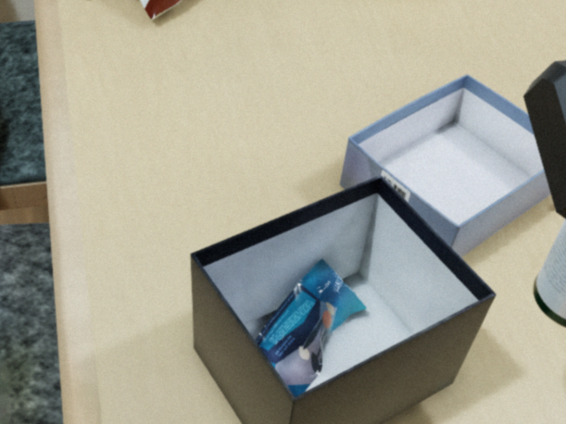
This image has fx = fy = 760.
Kindly provide the distance between the surface at (214, 38) and the black box near (445, 321). (Unit: inches) Roughly is fine. Use a full sentence.
Answer: The Euclidean distance from the surface at (214, 38) to the black box near (445, 321) measures 19 inches.
Which is farther from the spot the photo was taken from, the black box near (445, 321) or the surface at (107, 247)? Use a full sentence.
Answer: When the black box near (445, 321) and the surface at (107, 247) are compared by camera distance, the farther is the surface at (107, 247).
Estimate, in the real 3D scene, the distance from the surface at (107, 247) to the surface at (559, 198). (Unit: inches) Roughly is fine. Use a full sentence.
Answer: The surface at (559, 198) lies at a distance from the surface at (107, 247) of about 16 inches.
Which of the surface at (316, 148) and the surface at (559, 198) is the camera farther from? Use a full sentence.
Answer: Depth comparison of the surface at (316, 148) and the surface at (559, 198): the farther is the surface at (316, 148).
From this vantage point, how far off is the surface at (203, 118)? (Unit: inches) Roughly is fine. Use a full sentence.
Answer: The estimated depth of the surface at (203, 118) from the camera is 29 inches.
Is the surface at (214, 38) nearer the camera than the surface at (565, 231) is?
Answer: no
In three-dimensional space, how far apart are the surface at (316, 148) and the surface at (339, 379)? (Unit: inches) Roughly is fine. Use a full sentence.
Answer: Measured in 3D, the distance from the surface at (316, 148) to the surface at (339, 379) is 13 inches.
What's the camera depth reading for the surface at (339, 379)? (Unit: inches) Roughly is fine. Use a full sentence.
Answer: From where the picture was taken, the surface at (339, 379) is about 17 inches away.
